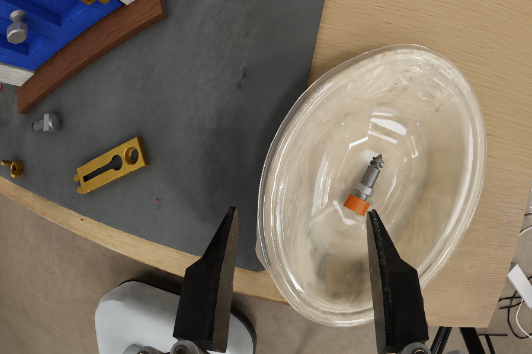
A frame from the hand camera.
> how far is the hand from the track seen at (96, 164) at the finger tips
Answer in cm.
Roughly 26.7cm
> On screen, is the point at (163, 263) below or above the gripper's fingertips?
Below
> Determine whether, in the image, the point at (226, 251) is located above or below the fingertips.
Below
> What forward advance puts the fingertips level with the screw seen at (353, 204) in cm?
Roughly 7.4cm
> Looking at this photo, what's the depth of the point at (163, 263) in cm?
Roughly 28.5cm
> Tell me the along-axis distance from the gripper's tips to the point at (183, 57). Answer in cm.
Roughly 19.0cm
